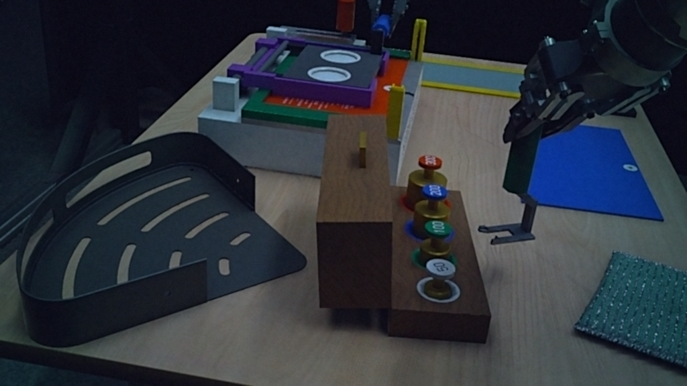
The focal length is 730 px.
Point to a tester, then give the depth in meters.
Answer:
[325, 65], 0.837 meters

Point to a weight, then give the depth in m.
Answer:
(436, 291), 0.545 m

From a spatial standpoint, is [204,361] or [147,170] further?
[147,170]

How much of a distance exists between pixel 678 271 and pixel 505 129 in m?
0.21

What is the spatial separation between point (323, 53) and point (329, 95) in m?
0.12

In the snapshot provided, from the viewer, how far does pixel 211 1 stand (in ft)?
6.83

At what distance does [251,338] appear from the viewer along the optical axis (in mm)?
527

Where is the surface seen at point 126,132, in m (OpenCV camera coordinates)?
(-0.625, -0.175, 2.115)

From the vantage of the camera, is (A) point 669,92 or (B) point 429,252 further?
(A) point 669,92

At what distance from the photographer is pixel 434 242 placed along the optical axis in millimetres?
577

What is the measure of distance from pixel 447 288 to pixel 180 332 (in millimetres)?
198

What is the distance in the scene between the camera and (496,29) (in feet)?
6.51

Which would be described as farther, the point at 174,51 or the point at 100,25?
the point at 174,51

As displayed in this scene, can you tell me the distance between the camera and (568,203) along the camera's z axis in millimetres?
742

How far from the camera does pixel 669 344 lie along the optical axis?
0.54 m

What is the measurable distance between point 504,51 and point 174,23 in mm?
958

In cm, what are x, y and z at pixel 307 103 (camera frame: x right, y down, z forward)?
(-3.8, -9.5, 78.1)

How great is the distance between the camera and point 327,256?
50.8cm

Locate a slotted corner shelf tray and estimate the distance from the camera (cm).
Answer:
(176, 285), 53.5 cm

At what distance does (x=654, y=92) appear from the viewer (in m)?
0.48
